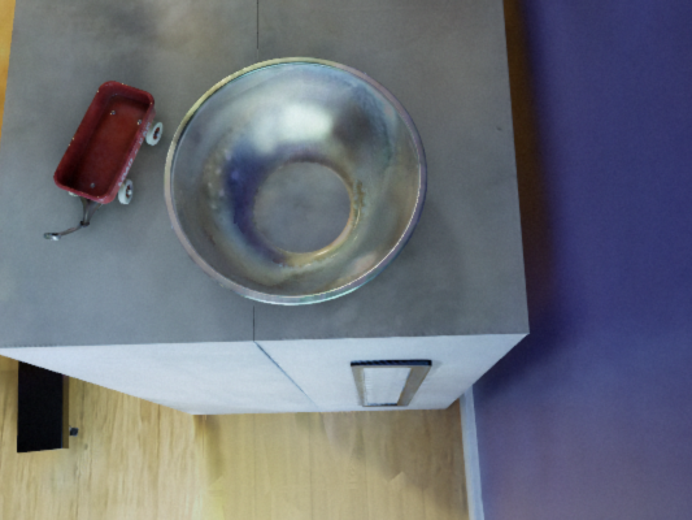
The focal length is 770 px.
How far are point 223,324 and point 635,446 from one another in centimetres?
32.4

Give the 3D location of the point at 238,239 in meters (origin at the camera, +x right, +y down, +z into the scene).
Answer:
(-0.088, -0.016, 0.633)

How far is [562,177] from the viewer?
60.2cm

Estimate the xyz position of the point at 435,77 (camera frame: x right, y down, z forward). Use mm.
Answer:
(79, -161, 677)

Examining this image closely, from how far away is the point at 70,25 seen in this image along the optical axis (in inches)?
27.68

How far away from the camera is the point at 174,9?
704 millimetres

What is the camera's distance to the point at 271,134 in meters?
0.65

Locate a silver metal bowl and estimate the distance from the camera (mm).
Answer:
[334,157], 655 mm

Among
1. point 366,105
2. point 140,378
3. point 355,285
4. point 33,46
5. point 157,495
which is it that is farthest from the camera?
point 157,495

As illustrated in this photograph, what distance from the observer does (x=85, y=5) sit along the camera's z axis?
70.8 cm

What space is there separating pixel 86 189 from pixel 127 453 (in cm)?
82.8

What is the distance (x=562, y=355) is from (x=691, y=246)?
0.28 m

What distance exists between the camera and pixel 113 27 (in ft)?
2.30

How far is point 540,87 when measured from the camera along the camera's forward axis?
2.162 feet

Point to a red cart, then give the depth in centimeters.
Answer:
[101, 128], 64.7 centimeters

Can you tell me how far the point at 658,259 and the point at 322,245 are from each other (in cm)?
29.5

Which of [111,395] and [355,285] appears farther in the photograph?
[111,395]

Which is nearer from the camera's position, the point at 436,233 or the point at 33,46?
the point at 436,233

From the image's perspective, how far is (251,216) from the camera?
646mm
